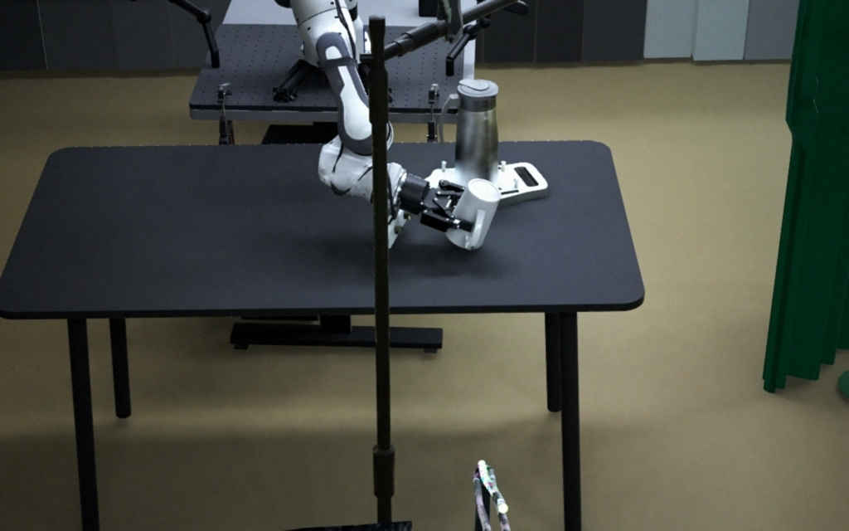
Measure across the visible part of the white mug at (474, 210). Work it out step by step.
Real size ≈ 14.4 cm
Opposite edges: (460, 246), (486, 180)
Size in the image = √((486 − 460)² + (246 − 180)²) = 71 px
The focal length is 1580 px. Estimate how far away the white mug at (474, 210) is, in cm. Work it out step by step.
Depth = focal length × real size / size in the image = 1580 × 14.4 / 71 = 320.5 cm
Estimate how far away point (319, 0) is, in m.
3.226
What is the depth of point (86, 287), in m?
3.158
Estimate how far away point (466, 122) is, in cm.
334.6
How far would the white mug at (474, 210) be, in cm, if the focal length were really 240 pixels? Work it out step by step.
Depth = focal length × real size / size in the image = 240 × 14.4 / 71 = 48.7 cm
